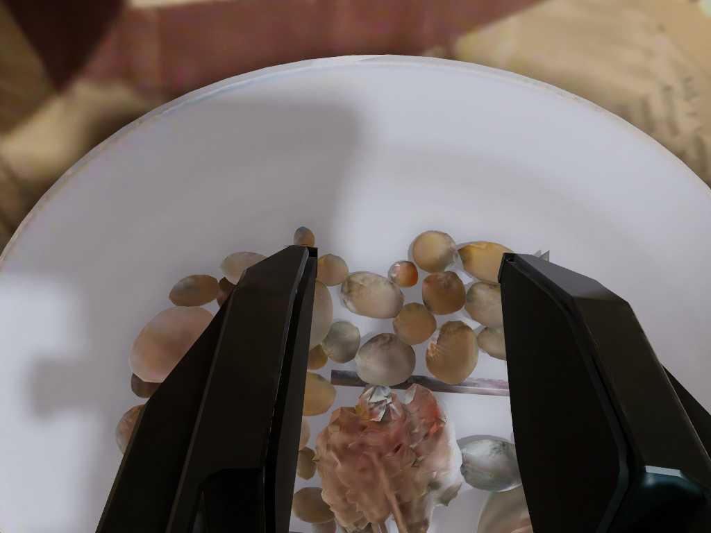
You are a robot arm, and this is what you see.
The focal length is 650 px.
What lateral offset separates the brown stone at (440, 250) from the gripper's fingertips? 0.6 centimeters to the right.
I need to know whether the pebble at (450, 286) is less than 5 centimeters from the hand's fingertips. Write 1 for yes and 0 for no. 1
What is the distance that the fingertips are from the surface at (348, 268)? 3.0 centimeters.
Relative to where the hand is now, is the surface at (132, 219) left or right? Left.
